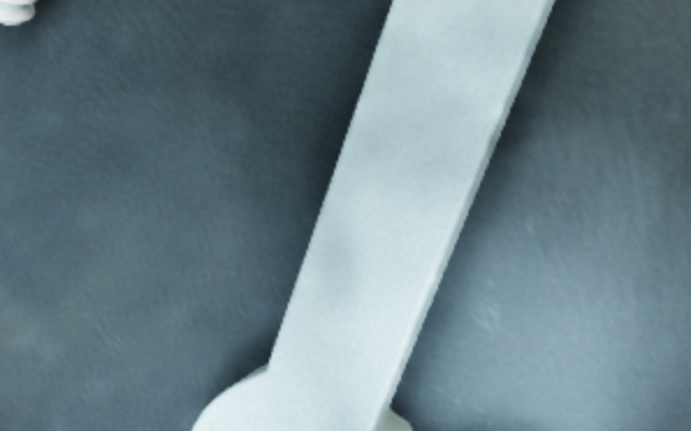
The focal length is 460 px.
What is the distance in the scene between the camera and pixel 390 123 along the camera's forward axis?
6.7 cm

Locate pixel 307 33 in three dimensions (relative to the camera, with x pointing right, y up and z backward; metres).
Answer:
(-0.005, 0.031, -0.083)

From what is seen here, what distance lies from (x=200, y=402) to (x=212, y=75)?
0.212ft

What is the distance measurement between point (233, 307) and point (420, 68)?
2.27 inches

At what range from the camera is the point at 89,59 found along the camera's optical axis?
0.102 metres

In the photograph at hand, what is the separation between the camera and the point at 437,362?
0.077 metres

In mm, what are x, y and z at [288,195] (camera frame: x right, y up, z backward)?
(-9, 3, -87)

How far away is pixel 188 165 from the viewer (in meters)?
0.095

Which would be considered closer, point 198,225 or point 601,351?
point 601,351

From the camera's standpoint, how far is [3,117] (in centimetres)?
11.3

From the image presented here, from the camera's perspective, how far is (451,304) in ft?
0.248

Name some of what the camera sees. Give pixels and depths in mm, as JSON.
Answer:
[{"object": "grey wrench", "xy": [430, 105], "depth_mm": 64}]

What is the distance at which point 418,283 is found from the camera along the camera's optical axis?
0.067m

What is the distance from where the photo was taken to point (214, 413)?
0.083m

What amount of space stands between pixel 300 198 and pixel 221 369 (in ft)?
0.127

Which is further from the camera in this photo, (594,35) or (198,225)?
(198,225)

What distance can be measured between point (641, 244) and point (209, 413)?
0.077m
